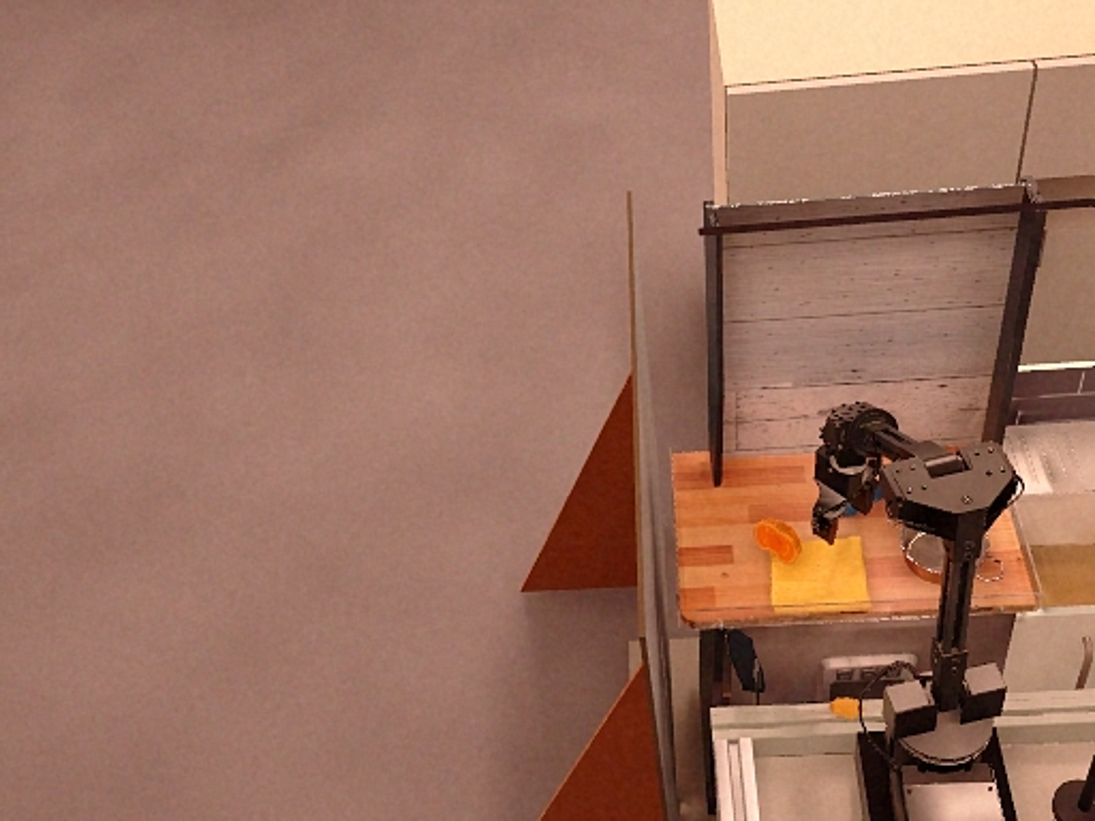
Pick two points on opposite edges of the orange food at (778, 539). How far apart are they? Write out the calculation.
Actual size ≈ 5.9 cm
Opposite edges: (760, 521), (797, 558)
Apparent size = sqrt((797 - 760)^2 + (558 - 521)^2) = 52 px
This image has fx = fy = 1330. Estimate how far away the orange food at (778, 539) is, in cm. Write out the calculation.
Distance from the camera = focal length * actual size / apparent size = 1330 * 5.9 / 52 = 150.9 cm
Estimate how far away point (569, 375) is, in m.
2.553
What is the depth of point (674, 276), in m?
2.725
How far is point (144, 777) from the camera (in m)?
2.029
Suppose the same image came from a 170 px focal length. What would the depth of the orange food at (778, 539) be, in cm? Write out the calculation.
Distance from the camera = focal length * actual size / apparent size = 170 * 5.9 / 52 = 19.3 cm
